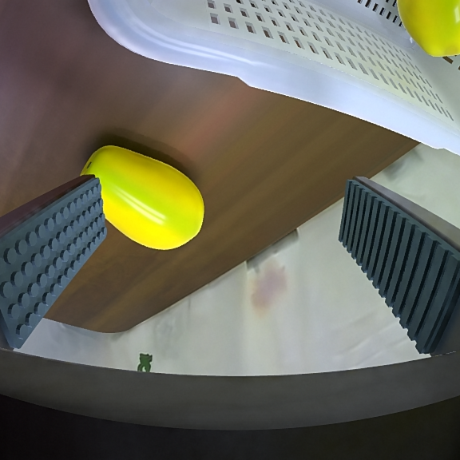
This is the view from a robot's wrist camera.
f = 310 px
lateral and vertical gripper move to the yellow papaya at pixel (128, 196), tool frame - left 7 cm, down 3 cm
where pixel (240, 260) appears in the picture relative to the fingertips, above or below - below
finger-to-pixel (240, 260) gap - 30 cm
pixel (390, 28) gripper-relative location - right 13 cm, up 11 cm, forward 11 cm
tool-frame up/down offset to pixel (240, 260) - down 16 cm
